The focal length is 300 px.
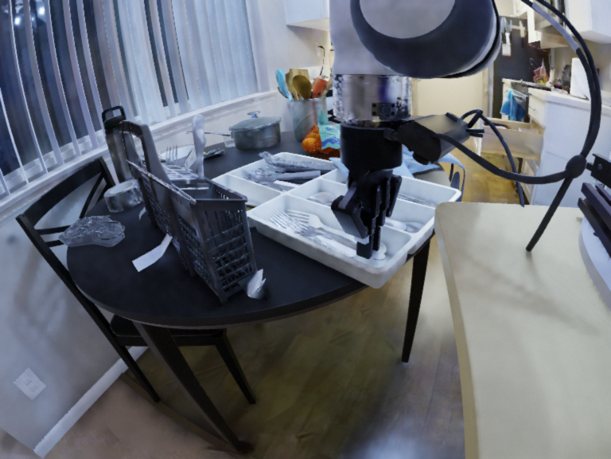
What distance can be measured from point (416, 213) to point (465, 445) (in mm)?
419

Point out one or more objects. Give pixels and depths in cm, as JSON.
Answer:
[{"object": "chair", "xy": [121, 331], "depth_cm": 72.4}, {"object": "wooden spoon", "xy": [297, 80], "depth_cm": 90.7}, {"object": "grey dishwasher cutlery basket", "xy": [169, 201], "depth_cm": 38.5}, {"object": "forks", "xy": [310, 232], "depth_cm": 46.4}, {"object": "crumpled clear bag", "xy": [103, 228], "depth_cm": 58.6}]

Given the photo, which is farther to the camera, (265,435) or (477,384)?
(265,435)

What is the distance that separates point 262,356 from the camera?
114.5 cm

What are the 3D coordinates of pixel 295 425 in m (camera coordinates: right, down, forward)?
(-0.033, 0.659, 0.870)

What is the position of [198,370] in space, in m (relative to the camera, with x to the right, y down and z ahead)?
(-0.438, 0.578, 1.094)

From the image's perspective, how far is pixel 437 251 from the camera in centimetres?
160.3

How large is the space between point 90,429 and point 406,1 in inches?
57.82

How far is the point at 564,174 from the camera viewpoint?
0.439ft

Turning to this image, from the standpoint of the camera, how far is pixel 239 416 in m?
0.91

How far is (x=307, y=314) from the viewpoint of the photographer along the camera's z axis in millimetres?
1328

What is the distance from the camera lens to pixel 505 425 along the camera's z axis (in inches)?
3.51

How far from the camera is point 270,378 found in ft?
3.45

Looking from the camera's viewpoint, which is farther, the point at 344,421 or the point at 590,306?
the point at 344,421

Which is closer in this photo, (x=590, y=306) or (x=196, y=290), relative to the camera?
(x=590, y=306)

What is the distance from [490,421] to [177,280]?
17.65 inches

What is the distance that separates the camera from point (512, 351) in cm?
12.0

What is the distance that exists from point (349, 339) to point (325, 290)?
2.885ft
